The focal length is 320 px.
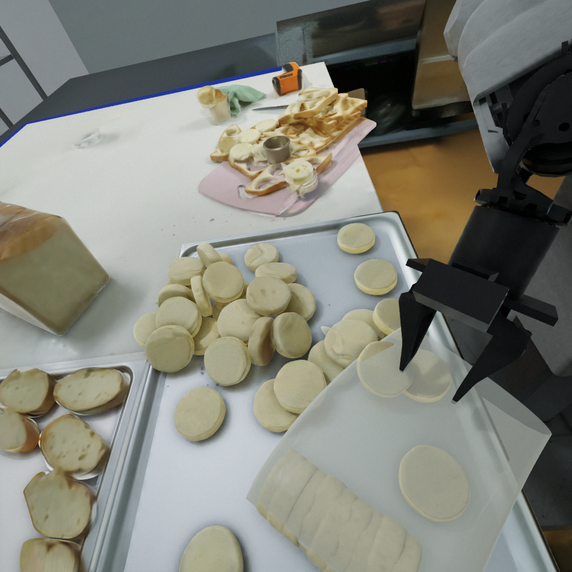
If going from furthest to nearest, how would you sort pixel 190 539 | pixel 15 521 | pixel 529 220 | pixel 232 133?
pixel 232 133, pixel 15 521, pixel 190 539, pixel 529 220

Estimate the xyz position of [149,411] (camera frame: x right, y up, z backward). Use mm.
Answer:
(-148, -136, -346)

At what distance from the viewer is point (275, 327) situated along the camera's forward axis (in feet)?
1.122

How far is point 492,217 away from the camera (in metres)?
0.225

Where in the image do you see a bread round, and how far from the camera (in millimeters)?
(379, 346), 314 millimeters

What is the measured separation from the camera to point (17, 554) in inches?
11.24

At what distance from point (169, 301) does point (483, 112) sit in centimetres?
36.4

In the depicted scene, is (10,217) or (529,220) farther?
(10,217)

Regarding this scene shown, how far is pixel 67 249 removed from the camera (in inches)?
17.26

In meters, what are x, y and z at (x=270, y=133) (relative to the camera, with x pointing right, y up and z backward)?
(-0.032, 0.320, -0.672)

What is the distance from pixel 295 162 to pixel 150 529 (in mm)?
535

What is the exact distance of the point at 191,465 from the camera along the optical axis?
0.309m

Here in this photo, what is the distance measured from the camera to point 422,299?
0.641ft

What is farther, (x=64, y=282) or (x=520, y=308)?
(x=64, y=282)

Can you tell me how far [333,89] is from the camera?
0.701 metres

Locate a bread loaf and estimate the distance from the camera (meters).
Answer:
(46, 280), 0.418 meters

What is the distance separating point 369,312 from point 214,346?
0.181 meters

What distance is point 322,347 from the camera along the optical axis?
35.2cm

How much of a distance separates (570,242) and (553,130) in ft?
1.064
